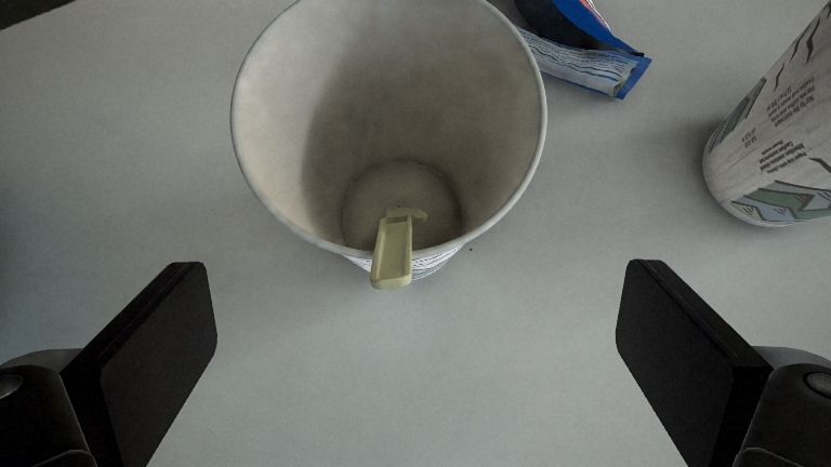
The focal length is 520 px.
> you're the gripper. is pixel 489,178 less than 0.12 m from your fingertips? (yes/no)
Yes
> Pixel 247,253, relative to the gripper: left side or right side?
left
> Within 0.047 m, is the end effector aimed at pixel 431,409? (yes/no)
No
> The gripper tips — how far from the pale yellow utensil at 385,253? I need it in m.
0.010
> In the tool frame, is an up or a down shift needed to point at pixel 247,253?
down
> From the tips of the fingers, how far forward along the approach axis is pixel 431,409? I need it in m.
0.076
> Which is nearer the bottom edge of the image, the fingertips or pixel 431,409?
Pixel 431,409
